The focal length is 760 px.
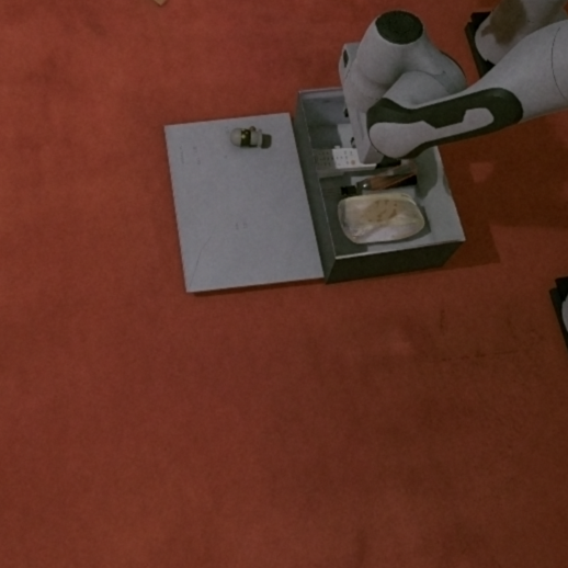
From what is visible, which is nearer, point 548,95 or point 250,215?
point 548,95

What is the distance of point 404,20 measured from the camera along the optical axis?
42.66 inches

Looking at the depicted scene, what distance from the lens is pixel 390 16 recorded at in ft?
3.56

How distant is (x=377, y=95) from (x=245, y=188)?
349 mm

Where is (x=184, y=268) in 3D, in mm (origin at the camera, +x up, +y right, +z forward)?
(29, -176, 1350)

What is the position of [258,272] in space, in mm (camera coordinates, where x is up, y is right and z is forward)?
(21, -46, 1362)

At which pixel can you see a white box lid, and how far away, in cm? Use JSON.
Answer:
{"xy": [242, 204], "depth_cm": 140.9}

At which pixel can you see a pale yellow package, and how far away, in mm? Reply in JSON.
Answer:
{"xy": [402, 216], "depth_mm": 1405}

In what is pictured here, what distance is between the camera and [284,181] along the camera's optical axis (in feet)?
4.72

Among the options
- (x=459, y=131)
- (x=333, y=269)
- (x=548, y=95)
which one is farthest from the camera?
(x=333, y=269)

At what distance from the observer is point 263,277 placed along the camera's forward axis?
4.460 ft

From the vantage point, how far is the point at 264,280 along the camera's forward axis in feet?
4.46

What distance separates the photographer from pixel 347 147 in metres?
1.51

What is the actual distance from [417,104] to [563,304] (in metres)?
0.57

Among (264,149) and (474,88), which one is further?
(264,149)

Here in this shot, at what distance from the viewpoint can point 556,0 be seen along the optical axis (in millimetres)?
1397

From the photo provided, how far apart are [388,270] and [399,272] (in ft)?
0.11

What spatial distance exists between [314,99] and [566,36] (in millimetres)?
614

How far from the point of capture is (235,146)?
1.45m
